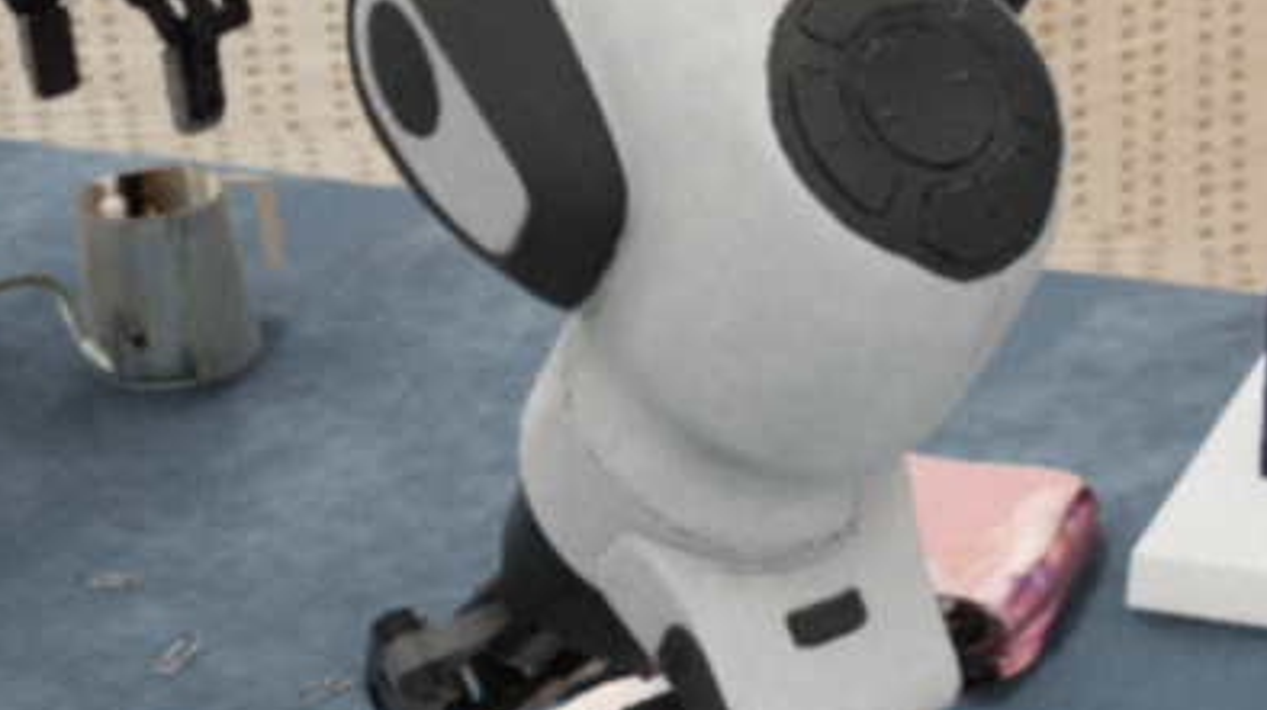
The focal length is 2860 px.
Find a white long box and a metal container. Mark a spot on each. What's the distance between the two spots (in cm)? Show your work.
White long box: at (1262, 550), depth ≈ 102.5 cm
Metal container: at (143, 258), depth ≈ 122.2 cm
Gap across the image ≈ 46.6 cm
Depth gap = 122.2 - 102.5 = 19.7 cm
Total distance = √(gap across the image² + depth gap²) = √(46.6² + 19.7²) = 50.6 cm
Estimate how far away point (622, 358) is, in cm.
64.8
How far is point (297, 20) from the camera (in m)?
2.10
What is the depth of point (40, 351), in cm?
129.1
